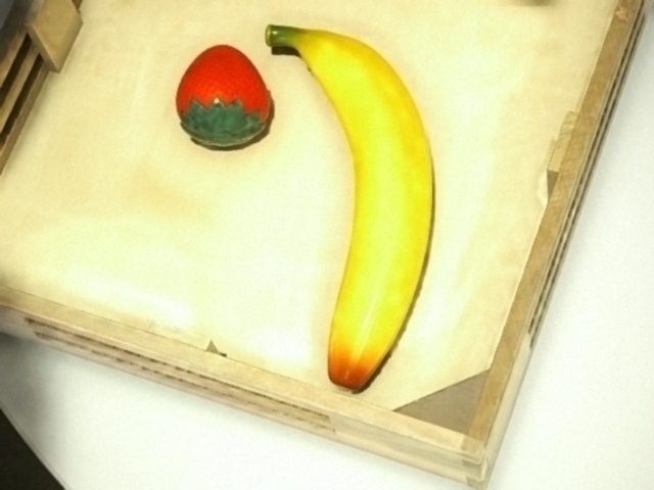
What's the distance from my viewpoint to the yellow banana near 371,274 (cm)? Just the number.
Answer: 77.3
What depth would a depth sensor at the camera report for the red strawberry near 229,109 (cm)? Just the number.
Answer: 81.1
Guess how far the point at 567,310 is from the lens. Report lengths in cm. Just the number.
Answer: 79.8
